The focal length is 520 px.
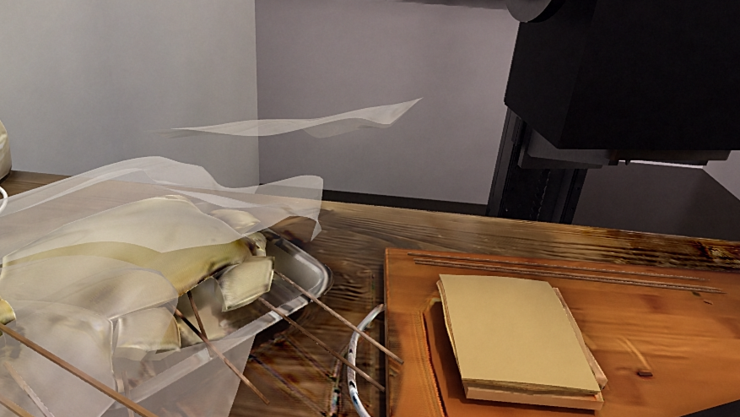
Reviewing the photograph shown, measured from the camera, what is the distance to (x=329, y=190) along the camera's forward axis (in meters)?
2.114

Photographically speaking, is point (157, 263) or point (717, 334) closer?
point (157, 263)

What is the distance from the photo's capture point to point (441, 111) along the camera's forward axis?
1926mm

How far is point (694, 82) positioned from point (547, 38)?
0.519 ft

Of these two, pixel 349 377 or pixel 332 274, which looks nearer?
pixel 349 377

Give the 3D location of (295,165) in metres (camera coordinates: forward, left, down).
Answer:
(2.063, 0.298, -0.173)

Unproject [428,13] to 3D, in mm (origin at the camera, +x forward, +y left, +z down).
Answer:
(1762, -195, -662)

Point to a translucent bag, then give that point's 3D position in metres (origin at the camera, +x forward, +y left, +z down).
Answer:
(153, 186), at (0.382, 0.161, -0.017)

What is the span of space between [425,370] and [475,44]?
1653 mm

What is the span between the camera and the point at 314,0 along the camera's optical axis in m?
1.759

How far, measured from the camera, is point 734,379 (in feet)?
1.132

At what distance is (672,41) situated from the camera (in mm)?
537

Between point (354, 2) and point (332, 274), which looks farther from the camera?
point (354, 2)

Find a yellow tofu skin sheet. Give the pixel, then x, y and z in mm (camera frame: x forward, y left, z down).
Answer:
(526, 333), at (335, -99, 78)

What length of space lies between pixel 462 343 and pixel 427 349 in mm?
31

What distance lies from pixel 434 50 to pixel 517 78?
1.214 metres

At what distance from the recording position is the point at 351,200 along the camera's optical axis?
205.3 cm

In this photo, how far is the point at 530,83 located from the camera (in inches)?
25.08

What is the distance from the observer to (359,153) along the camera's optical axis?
2.024 metres
